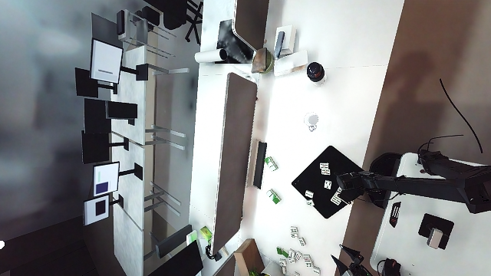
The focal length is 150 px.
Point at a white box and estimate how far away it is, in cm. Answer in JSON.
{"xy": [291, 31], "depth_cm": 89.0}
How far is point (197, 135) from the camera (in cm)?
154.0
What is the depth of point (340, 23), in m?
0.814
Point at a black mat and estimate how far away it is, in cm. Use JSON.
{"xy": [313, 175], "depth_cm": 93.6}
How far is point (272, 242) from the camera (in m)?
1.133
